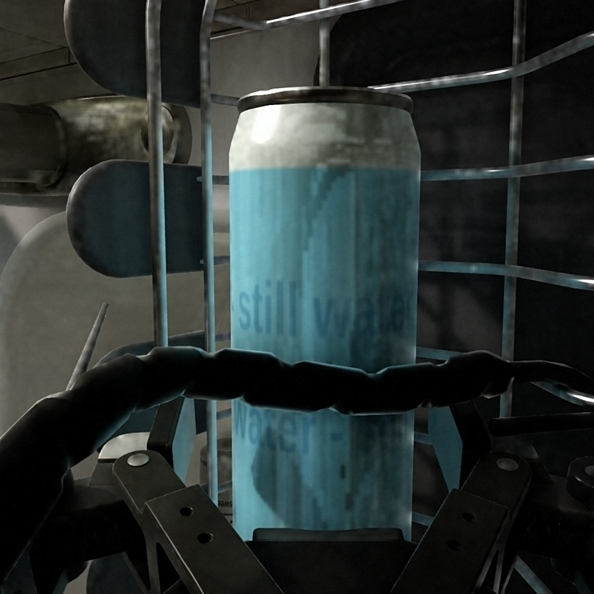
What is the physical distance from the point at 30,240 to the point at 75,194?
0.922 ft

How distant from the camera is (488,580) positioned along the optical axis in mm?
132

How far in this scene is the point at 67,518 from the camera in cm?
14.4

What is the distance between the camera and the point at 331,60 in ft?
0.872

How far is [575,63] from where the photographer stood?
0.736 feet

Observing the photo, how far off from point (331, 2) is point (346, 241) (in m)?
0.166

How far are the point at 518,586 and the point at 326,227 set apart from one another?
0.166 metres

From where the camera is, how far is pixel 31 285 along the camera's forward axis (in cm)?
49.6

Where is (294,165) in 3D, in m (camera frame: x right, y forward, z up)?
(-0.001, 0.184, 0.036)

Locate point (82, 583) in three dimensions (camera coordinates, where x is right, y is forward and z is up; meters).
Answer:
(-0.184, 0.574, -0.246)

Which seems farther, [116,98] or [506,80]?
[116,98]

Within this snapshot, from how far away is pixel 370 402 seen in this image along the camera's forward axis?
0.151m

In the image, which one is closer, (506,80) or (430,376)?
(430,376)

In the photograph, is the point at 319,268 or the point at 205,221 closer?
the point at 319,268

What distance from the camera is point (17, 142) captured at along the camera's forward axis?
38.4cm

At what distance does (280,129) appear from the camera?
0.185 m

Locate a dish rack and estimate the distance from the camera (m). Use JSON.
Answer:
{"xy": [170, 68], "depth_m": 0.230}

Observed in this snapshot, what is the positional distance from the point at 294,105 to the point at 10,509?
0.132 metres
